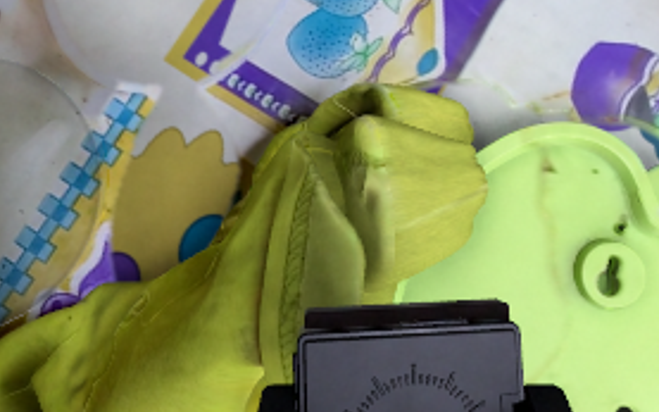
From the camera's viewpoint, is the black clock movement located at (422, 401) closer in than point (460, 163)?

Yes.

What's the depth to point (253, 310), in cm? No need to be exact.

Maybe 20cm.

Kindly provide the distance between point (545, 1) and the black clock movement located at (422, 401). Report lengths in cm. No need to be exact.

About 19cm, straight-line.

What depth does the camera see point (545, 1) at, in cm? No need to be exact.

About 25cm from the camera.

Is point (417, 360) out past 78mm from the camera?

Yes.

